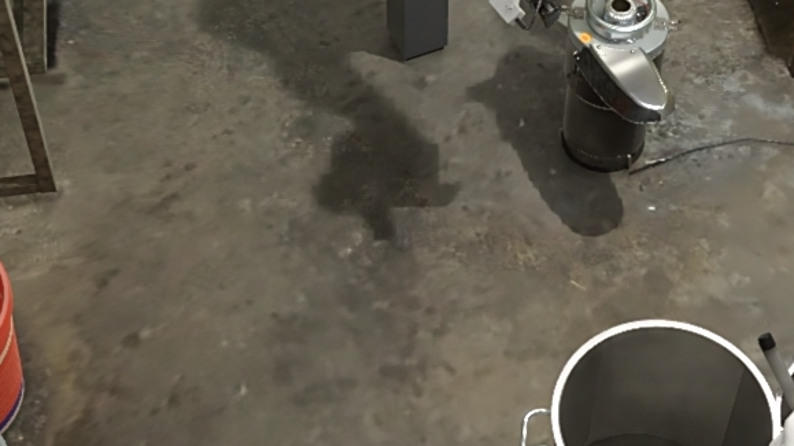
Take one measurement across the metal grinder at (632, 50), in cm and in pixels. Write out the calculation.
Real size ≈ 19.7 cm
Edge pixels: (578, 68), (666, 40)
Size in the image = √((666 − 578)² + (68 − 40)²) = 92 px
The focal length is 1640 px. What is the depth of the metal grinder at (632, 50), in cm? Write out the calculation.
Distance = focal length × real size / size in the image = 1640 × 19.7 / 92 = 351.2 cm
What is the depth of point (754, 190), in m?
3.81
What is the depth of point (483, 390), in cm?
342.6
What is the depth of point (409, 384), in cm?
342.6
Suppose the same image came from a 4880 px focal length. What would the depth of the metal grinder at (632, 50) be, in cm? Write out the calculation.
Distance = focal length × real size / size in the image = 4880 × 19.7 / 92 = 1045.0 cm
